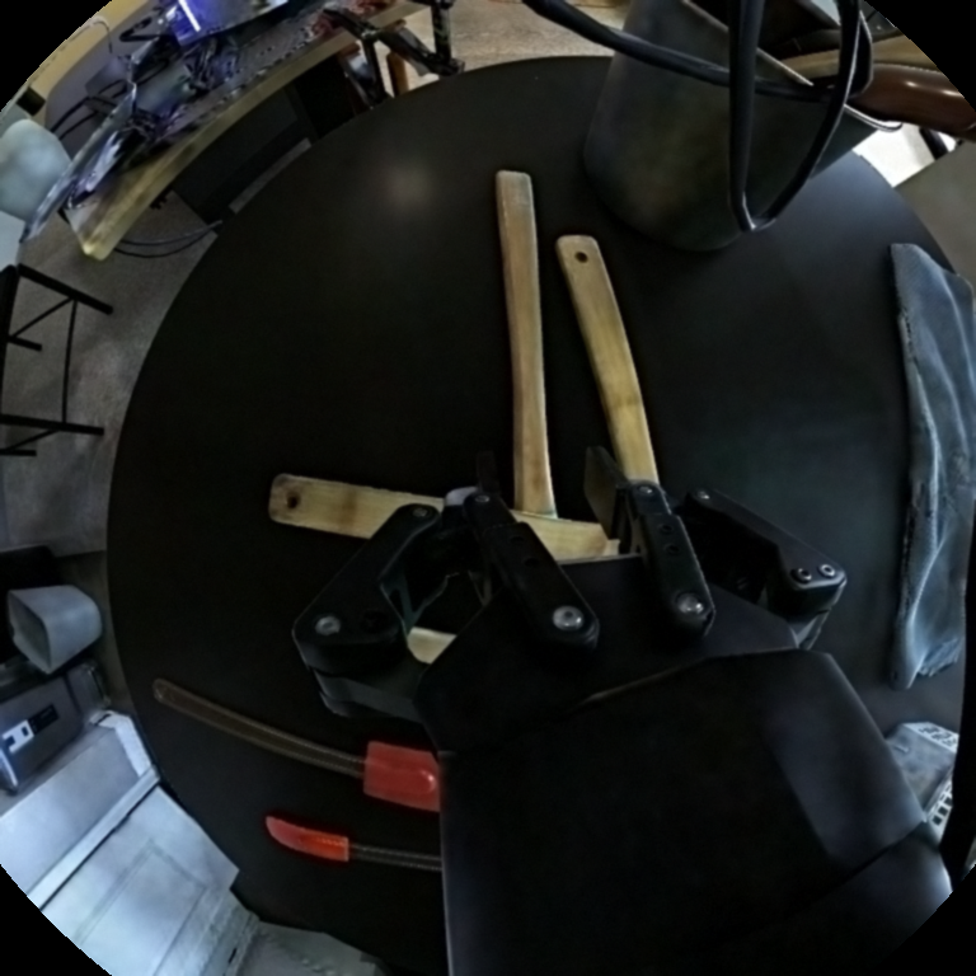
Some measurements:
To reach the wooden spatula at (x=615, y=371), the hand has to go right.
Aligning the TCP with the point at (x=360, y=385) requires a shift to the left.
Measured in the wrist cam image, the wooden spatula at (x=615, y=371)'s vertical distance from the end effector's aim line is 2.9 cm up.
From the fingertips, the distance to the point at (x=661, y=89) comes to 18.6 cm.
In the left-right direction, the point at (x=843, y=514) is displaced from the claw by 24.8 cm right.
